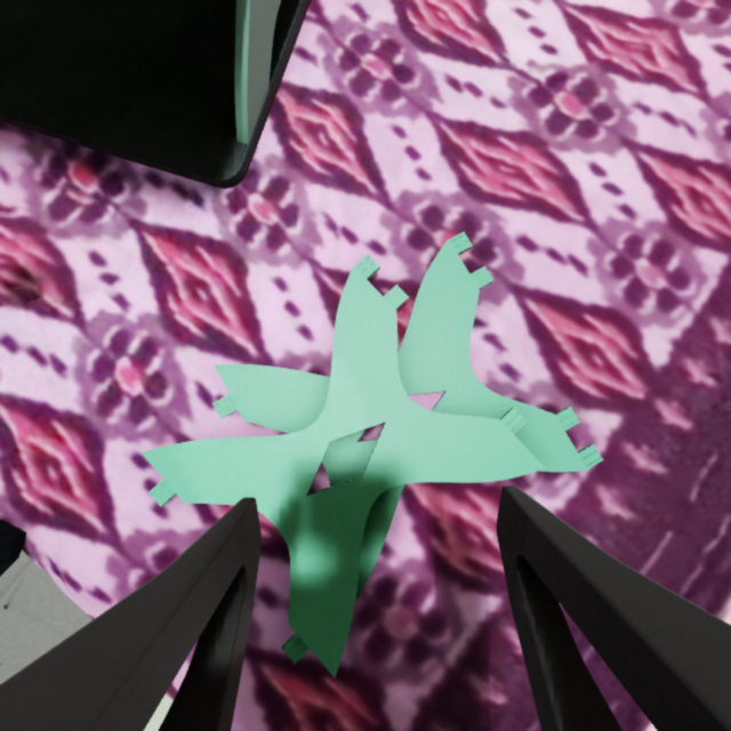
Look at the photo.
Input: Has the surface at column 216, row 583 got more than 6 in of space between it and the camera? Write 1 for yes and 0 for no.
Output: 0
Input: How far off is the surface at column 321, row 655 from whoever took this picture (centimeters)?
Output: 20.1 cm, roughly.
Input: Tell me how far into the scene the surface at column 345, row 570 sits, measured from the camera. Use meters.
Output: Approximately 0.206 m.
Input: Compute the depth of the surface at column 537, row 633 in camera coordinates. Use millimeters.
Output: 91 mm, roughly.
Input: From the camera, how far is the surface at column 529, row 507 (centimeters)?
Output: I'd estimate 9.5 cm.
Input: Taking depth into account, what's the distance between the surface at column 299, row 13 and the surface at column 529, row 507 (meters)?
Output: Roughly 0.264 m in a straight line.
